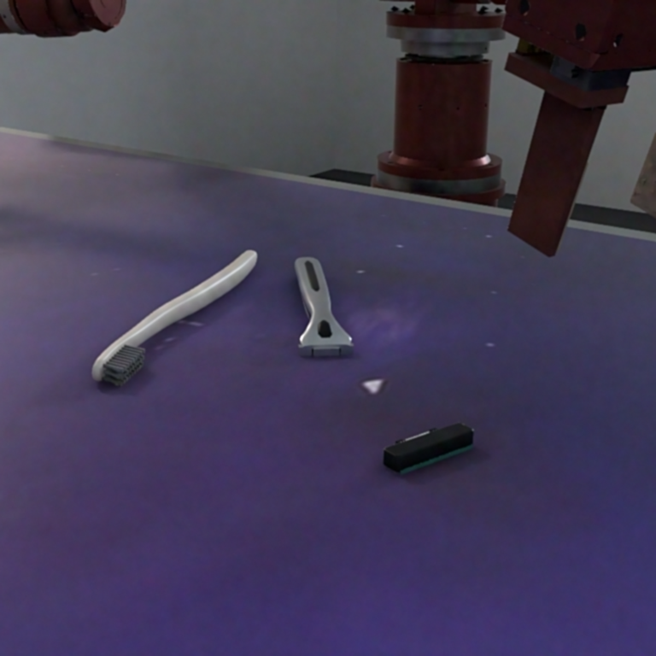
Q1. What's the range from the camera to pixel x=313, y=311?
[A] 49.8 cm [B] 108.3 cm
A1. [A] 49.8 cm

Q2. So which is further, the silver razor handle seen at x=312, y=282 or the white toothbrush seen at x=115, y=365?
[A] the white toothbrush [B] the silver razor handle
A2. [B] the silver razor handle

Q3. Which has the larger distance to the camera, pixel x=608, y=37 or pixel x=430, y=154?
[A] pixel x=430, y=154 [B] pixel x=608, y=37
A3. [A] pixel x=430, y=154

